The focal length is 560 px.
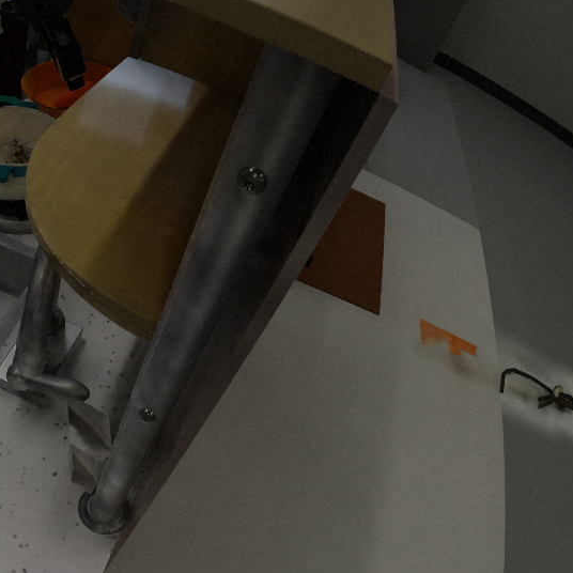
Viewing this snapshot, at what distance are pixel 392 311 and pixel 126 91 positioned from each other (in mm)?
1354

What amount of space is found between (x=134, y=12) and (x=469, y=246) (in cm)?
189.1

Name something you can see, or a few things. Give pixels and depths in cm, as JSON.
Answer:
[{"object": "metal faucet", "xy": [37, 295], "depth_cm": 32.0}]

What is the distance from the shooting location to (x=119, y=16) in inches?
28.39

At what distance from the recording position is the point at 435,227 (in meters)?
2.101

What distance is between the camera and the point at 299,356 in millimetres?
1396

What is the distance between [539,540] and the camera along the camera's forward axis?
1.328 m

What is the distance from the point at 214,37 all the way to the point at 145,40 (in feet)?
0.199

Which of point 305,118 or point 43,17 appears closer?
point 305,118

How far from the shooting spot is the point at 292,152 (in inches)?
6.65

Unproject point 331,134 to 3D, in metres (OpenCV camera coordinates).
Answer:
(0.018, -0.055, 0.197)

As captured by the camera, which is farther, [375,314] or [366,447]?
[375,314]

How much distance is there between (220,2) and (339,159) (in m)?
0.054

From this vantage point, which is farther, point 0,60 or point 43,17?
point 0,60

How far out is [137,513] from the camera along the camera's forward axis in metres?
0.340

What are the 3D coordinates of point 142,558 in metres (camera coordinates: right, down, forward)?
(-0.252, 0.503, 0.915)

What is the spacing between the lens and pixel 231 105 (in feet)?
1.456

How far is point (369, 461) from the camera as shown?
127.3 centimetres
